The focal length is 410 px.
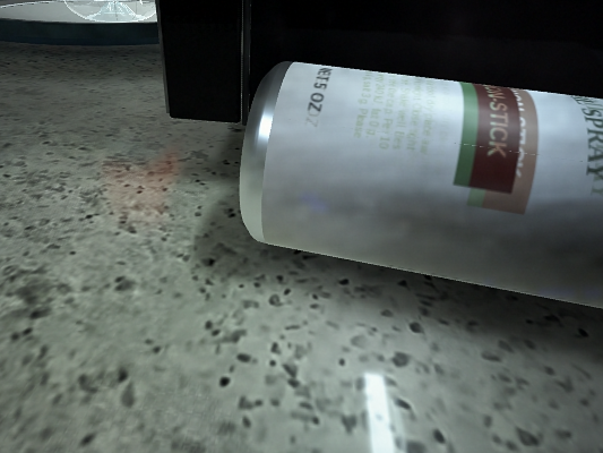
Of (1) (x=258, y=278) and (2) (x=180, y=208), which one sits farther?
(2) (x=180, y=208)

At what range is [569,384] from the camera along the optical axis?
9.9cm

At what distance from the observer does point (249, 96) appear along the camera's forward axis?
13.8cm

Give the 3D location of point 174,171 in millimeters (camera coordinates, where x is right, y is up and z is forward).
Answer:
(-52, 23, 166)

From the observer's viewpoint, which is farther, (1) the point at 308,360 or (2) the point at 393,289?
(2) the point at 393,289

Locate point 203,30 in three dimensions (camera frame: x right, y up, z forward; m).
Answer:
(-0.031, 0.062, 0.127)

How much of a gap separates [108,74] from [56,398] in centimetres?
24.3

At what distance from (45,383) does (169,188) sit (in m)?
0.085

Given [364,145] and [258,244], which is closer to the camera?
[364,145]

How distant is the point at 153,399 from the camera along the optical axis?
3.33 inches

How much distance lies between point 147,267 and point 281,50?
0.259 feet

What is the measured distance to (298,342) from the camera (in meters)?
0.101

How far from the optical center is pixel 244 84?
136 mm

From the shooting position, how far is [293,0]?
0.399 ft

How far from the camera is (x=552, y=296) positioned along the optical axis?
10.8cm

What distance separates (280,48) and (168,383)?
10.2cm

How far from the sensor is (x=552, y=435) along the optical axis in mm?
88

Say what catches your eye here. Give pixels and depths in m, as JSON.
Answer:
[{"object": "white spray can", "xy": [458, 213], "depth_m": 0.094}]
